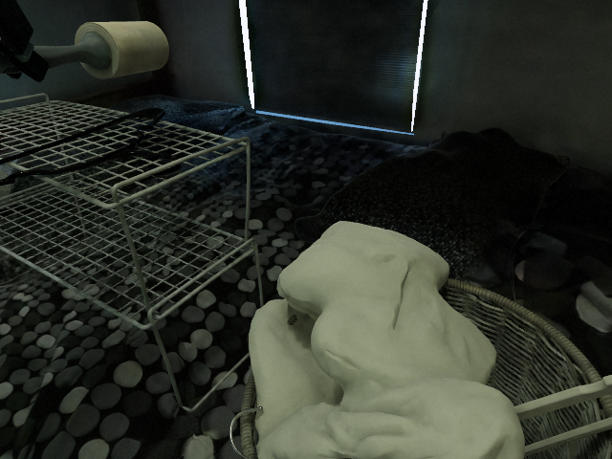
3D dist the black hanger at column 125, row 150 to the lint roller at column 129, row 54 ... 13.7 cm.
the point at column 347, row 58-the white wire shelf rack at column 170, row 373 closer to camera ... The white wire shelf rack at column 170, row 373.
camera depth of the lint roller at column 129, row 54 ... 49.4 cm.
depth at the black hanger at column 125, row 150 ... 57.9 cm.
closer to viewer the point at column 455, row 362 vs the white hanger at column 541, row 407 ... The white hanger at column 541, row 407.
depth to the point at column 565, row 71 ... 130.1 cm.
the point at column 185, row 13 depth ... 186.9 cm.
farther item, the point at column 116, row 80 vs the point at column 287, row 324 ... The point at column 116, row 80.
